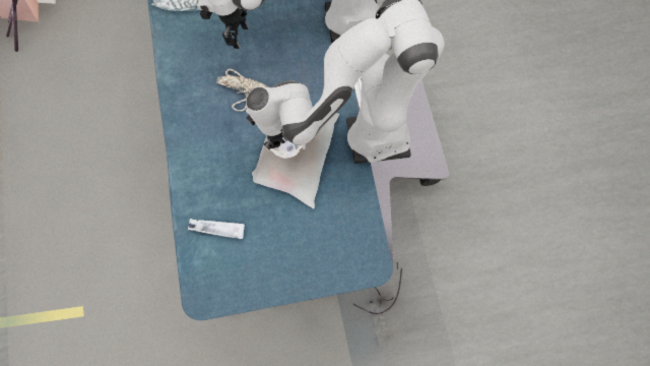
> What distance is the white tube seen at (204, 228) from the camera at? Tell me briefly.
About 6.4 feet.
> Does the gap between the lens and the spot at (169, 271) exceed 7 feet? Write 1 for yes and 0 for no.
1
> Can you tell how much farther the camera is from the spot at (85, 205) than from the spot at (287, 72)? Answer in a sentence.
The spot at (85, 205) sits 1.7 feet further back.
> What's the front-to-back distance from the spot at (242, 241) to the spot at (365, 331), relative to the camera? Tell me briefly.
Around 2.2 feet deeper.
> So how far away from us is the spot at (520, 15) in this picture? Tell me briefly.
10.9 feet or so.
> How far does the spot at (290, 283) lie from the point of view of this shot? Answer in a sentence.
The camera is 6.4 feet from the spot at (290, 283).
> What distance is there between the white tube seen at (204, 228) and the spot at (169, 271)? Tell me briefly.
approx 2.6 feet
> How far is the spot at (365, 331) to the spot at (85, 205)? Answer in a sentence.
The distance is about 4.6 feet.
